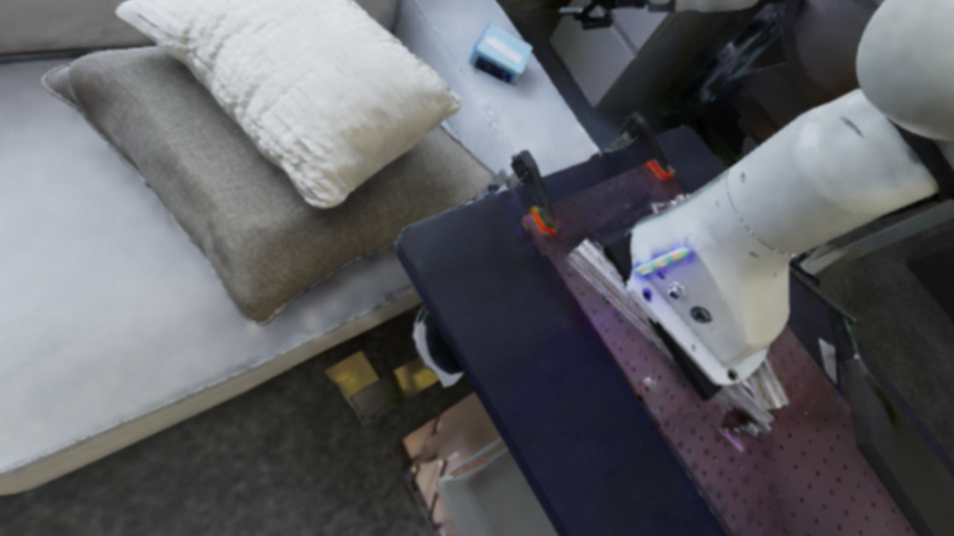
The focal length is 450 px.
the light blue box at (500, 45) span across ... 12.0 cm
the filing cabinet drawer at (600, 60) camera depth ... 179.5 cm
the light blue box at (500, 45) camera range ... 102.3 cm
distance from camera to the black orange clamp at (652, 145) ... 67.7 cm
